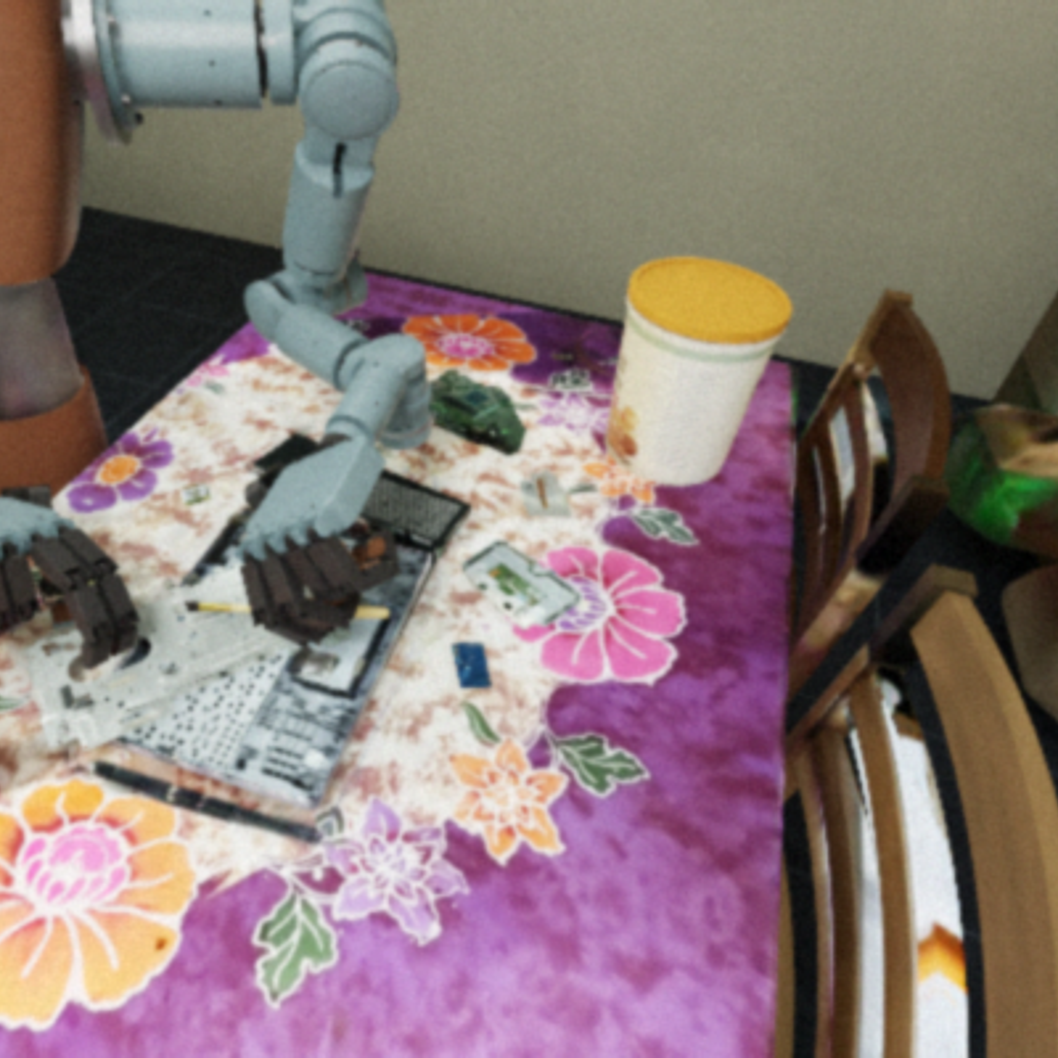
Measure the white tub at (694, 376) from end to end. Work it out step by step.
Physical size: about 27.1 cm
Edge pixels: (663, 483), (719, 262)
Size in pixels = sqrt((719 - 663)^2 + (483 - 262)^2) = 228 px
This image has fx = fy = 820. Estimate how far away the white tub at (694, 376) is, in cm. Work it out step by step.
Distance from the camera = focal length * physical size / size in pixels = 820 * 27.1 / 228 = 97.5 cm
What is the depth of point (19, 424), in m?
0.914
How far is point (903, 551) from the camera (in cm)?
75.0
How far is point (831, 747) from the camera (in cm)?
74.3
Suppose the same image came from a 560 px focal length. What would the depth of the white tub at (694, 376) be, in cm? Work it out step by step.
Distance from the camera = focal length * physical size / size in pixels = 560 * 27.1 / 228 = 66.6 cm
